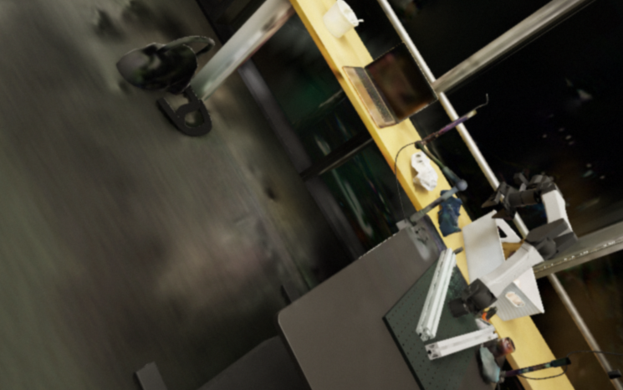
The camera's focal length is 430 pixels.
> Depth check: is the surface at <3, 336> in front of the white cloth at <425, 181> from the camera's point of view? (yes/no)
yes
> What's the 3D distance the dark navy cloth at <449, 209> to the white cloth at <425, 181>?
approximately 0.17m
> How far away from the viewer does the laptop at <387, 100> sit?
approximately 1.95m
> Which is the closer of the two, the dark navy cloth at <449, 209> or the surface at <139, 25>?
the dark navy cloth at <449, 209>
> Based on this photo, what's the distance between the laptop at <387, 100> and the surface at <223, 170>?
approximately 0.85m
> distance the surface at <3, 336> and the surface at <243, 163>
approximately 1.30m
> Report the point-to-point distance between the surface at <139, 25> and the surface at <127, 197>.
approximately 1.00m
> distance from camera to the surface at <127, 197>?
approximately 1.66m
